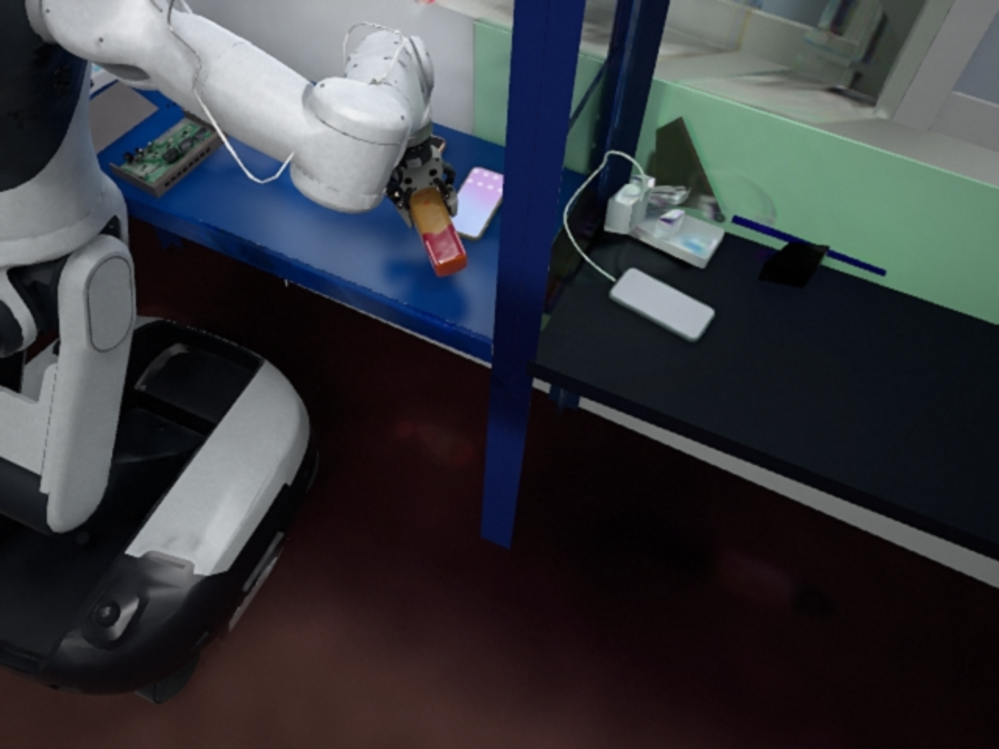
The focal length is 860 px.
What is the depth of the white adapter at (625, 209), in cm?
139.3
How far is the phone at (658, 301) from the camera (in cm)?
134.9
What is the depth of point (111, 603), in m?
1.417
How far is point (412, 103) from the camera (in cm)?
100.1
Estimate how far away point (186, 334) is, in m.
1.868
